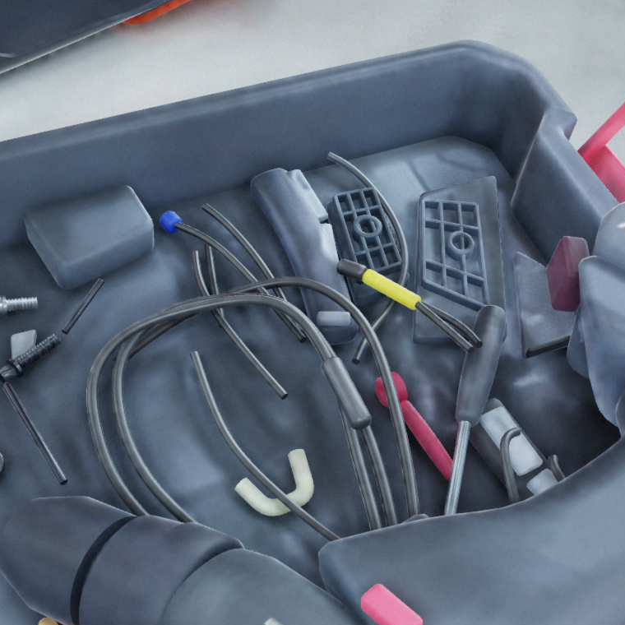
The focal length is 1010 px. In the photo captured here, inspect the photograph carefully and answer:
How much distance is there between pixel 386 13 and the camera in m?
0.51

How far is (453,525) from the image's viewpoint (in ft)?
0.87

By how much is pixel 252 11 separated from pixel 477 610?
33.8 centimetres

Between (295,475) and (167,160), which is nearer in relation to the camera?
(295,475)

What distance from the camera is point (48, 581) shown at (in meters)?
0.28

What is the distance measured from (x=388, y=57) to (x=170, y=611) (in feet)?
0.82

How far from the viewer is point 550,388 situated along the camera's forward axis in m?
0.38

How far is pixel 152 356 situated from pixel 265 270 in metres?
0.05

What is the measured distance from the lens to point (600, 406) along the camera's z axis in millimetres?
334

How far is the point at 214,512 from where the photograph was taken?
33.6 cm

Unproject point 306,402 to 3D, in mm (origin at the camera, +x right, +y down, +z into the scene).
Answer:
(-2, 33, 365)

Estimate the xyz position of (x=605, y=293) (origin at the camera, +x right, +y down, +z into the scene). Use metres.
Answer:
(0.089, -0.006, 0.305)

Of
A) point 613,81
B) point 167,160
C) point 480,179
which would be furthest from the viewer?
point 613,81

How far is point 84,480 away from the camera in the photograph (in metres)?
0.34

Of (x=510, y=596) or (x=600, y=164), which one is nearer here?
(x=510, y=596)

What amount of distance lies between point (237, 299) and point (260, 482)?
0.06 meters

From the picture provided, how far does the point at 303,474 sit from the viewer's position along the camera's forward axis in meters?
0.34
